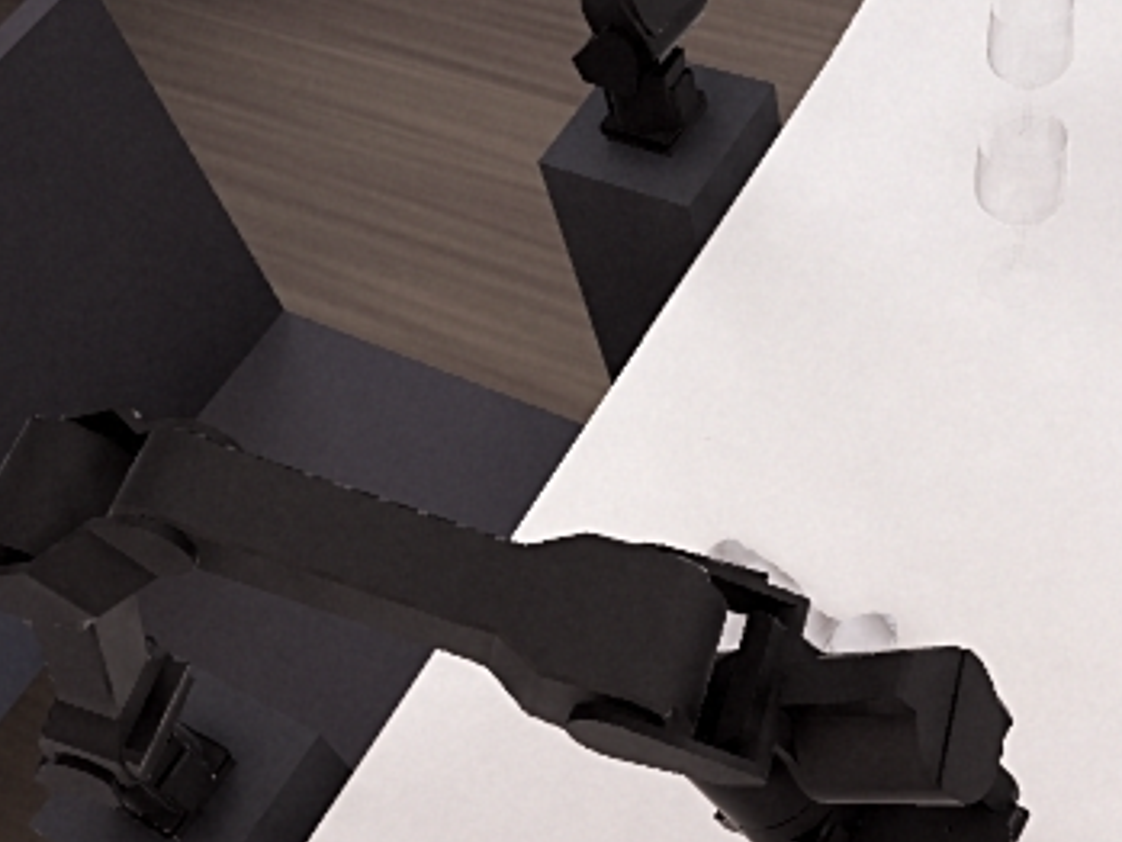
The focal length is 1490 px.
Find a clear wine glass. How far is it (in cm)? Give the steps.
Position in the image: (1030, 1)
Opposite edges: (987, 40), (1072, 40)
Size in pixels = 1072 - 987 = 85 px
Physical size ≈ 5.5 cm
Depth = focal length × physical size / size in pixels = 1490 × 5.5 / 85 = 96.4 cm
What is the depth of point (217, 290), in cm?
144.5
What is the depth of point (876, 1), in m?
1.208
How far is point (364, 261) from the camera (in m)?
2.195
